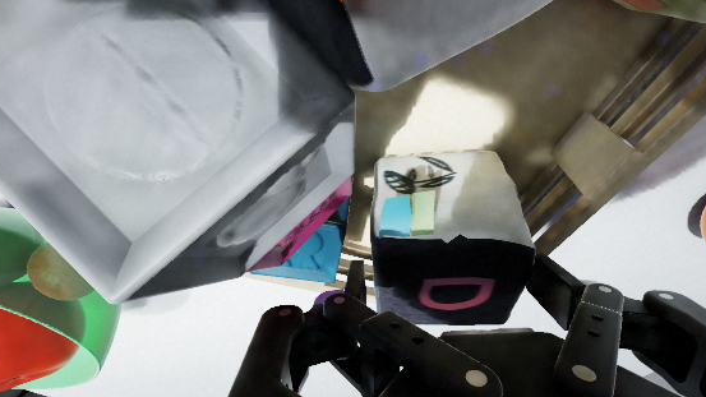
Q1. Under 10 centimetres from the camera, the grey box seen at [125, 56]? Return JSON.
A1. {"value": true}

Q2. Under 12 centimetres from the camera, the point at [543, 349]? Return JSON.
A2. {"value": true}

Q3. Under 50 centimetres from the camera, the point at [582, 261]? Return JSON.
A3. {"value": true}

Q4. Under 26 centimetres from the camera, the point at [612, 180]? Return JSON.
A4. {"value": true}

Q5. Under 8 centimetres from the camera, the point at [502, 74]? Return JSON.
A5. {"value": false}

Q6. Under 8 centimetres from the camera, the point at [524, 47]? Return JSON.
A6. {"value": false}

